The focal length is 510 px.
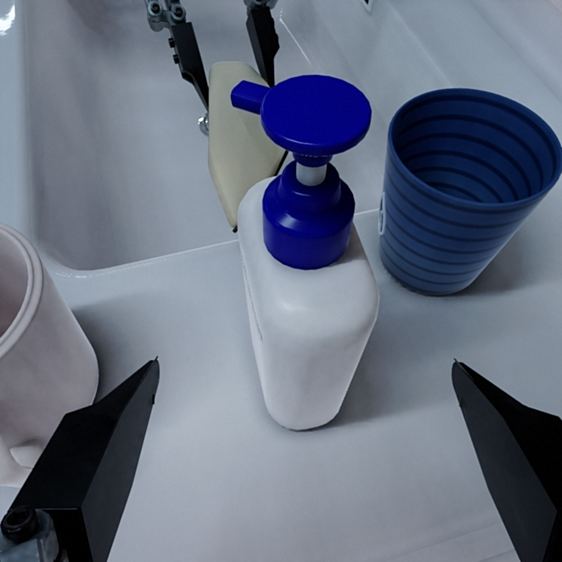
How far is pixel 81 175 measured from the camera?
0.475 metres

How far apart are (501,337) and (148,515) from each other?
0.680 feet

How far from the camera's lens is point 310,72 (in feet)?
2.132

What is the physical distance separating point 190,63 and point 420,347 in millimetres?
218

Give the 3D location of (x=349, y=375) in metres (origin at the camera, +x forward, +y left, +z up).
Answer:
(0.209, -0.028, -0.038)

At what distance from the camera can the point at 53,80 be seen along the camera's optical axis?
0.489m

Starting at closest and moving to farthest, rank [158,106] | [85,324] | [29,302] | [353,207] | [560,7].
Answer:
[353,207] → [29,302] → [85,324] → [560,7] → [158,106]

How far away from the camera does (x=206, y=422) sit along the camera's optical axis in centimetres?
26.2

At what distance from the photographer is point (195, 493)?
0.243 meters

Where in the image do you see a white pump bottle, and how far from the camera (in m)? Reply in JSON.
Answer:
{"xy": [296, 306], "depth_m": 0.168}

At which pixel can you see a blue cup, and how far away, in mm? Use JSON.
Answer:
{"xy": [440, 142], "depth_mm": 293}

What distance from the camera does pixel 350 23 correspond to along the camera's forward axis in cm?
56.4

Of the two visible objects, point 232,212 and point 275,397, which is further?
point 232,212

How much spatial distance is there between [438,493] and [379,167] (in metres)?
0.370

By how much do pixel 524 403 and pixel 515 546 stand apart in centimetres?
18.3

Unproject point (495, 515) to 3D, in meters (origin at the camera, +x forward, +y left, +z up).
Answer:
(0.237, -0.099, -0.108)

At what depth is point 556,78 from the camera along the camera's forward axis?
15.95 inches

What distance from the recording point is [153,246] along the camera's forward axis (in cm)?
49.7

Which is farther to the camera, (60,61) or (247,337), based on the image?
(60,61)
